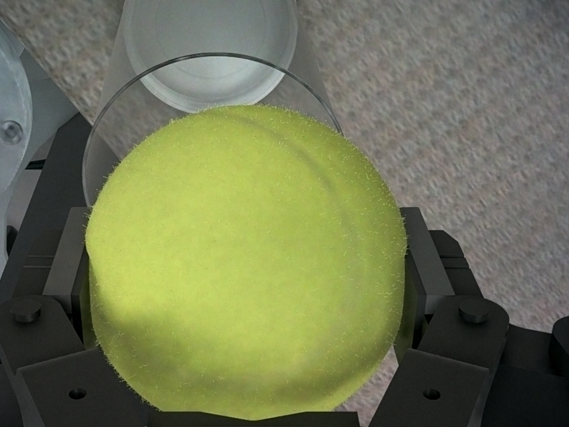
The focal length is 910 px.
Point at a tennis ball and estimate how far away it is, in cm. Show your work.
Location: (304, 288)
Edge pixels: (86, 249), (404, 273)
Size in the image = √((404 − 86)² + (273 − 249)²) = 319 px
Actual size ≈ 5.9 cm
Distance = focal length × actual size / size in the image = 910 × 5.9 / 319 = 16.8 cm
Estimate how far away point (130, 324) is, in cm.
16.3
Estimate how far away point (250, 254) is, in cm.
15.4
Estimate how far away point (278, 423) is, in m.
0.133
